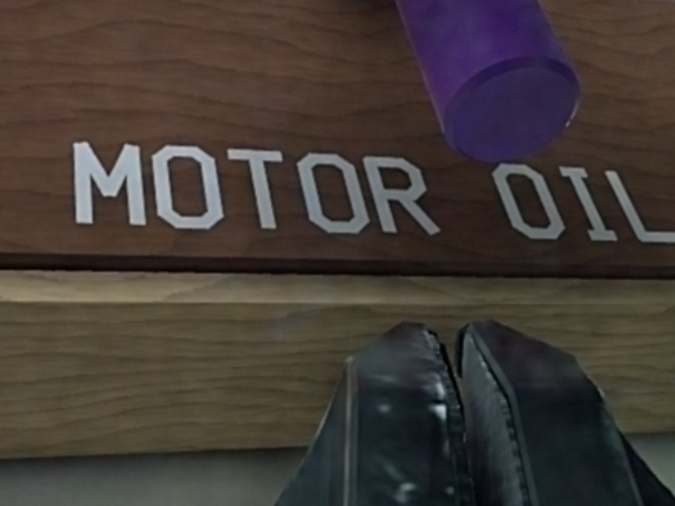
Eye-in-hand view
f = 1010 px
Q: From this vantage point, how far off is the point at (564, 184)? Answer in a sentence.
A: The depth of the point at (564, 184) is 18 centimeters.
Q: what depth is the point at (426, 236) at
Answer in a sentence.
A: From the lens, the point at (426, 236) is about 16 centimeters away.
Q: So is the point at (320, 208) further from the camera than 9 centimeters, would you say? Return a boolean.
A: true
